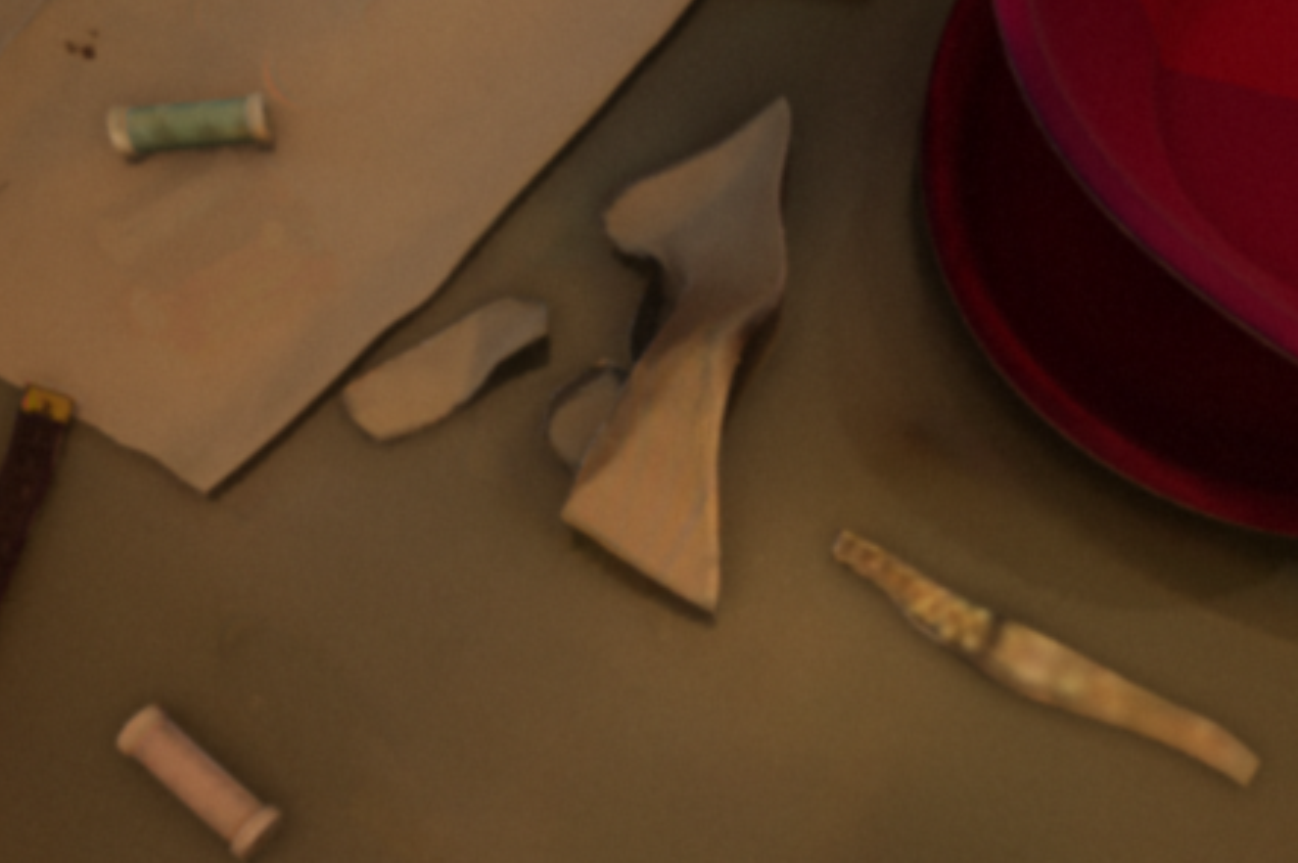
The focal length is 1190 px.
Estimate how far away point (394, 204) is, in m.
0.442
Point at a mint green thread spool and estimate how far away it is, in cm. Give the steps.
Pixel: (224, 118)
Edge pixels: (109, 133), (272, 119)
Apparent size = √((272 - 109)² + (133 - 119)²) = 164 px
Physical size ≈ 5.8 cm
Depth = focal length · physical size / apparent size = 1190 · 5.8 / 164 = 42.1 cm
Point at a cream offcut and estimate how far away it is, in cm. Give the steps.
Pixel: (418, 394)
Edge pixels: (358, 423), (545, 312)
Apparent size = √((545 - 358)² + (423 - 312)²) = 217 px
Physical size ≈ 7.8 cm
Depth = focal length · physical size / apparent size = 1190 · 7.8 / 217 = 42.8 cm
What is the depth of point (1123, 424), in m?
0.408
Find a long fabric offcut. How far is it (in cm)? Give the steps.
Pixel: (1055, 676)
Edge pixels: (831, 559), (1250, 778)
Apparent size = √((1250 - 831)² + (778 - 559)²) = 473 px
Physical size ≈ 15.6 cm
Depth = focal length · physical size / apparent size = 1190 · 15.6 / 473 = 39.2 cm
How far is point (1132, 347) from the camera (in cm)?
42.0
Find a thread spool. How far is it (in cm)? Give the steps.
Pixel: (227, 817)
Edge pixels: (132, 719), (266, 840)
Apparent size = √((266 - 132)² + (840 - 719)²) = 181 px
Physical size ≈ 6.1 cm
Depth = focal length · physical size / apparent size = 1190 · 6.1 / 181 = 40.1 cm
